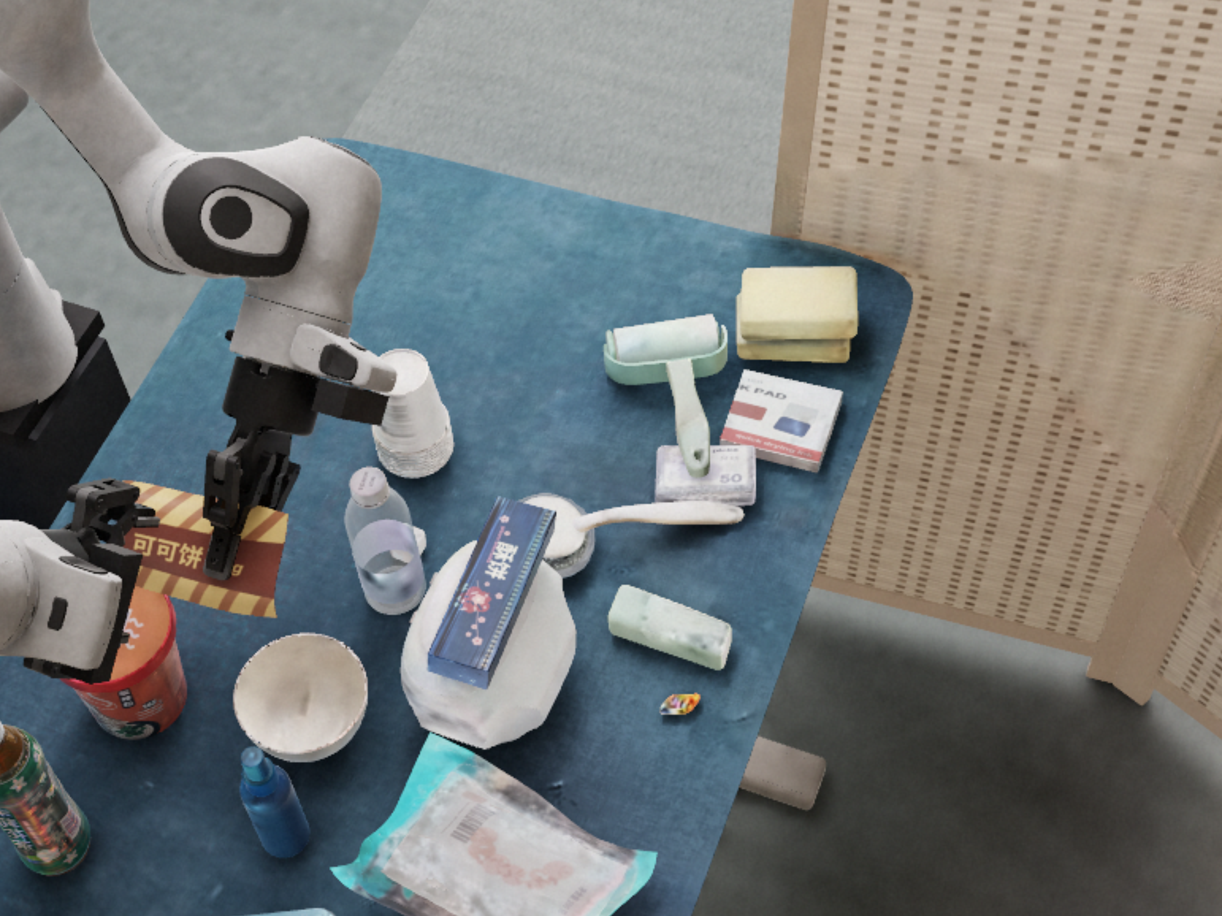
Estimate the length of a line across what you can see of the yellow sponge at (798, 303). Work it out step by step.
Actual size ≈ 10.9 cm
Edge pixels: (740, 304), (857, 302)
Size in pixels = √((857 - 740)² + (304 - 302)²) = 117 px
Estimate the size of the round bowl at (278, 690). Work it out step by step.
Actual size ≈ 11.5 cm
Edge pixels: (233, 698), (367, 698)
Size in pixels = 367 - 233 = 134 px
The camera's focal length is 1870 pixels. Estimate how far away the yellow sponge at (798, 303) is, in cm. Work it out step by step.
Distance = focal length × actual size / size in pixels = 1870 × 10.9 / 117 = 174.2 cm
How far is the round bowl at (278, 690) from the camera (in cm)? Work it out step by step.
Distance = focal length × actual size / size in pixels = 1870 × 11.5 / 134 = 160.5 cm
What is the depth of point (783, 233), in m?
1.958
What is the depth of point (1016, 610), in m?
2.390
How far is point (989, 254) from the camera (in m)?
1.880
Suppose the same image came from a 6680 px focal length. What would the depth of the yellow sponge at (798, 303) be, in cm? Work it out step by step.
Distance = focal length × actual size / size in pixels = 6680 × 10.9 / 117 = 622.3 cm
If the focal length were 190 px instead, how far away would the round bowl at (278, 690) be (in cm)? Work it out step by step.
Distance = focal length × actual size / size in pixels = 190 × 11.5 / 134 = 16.3 cm
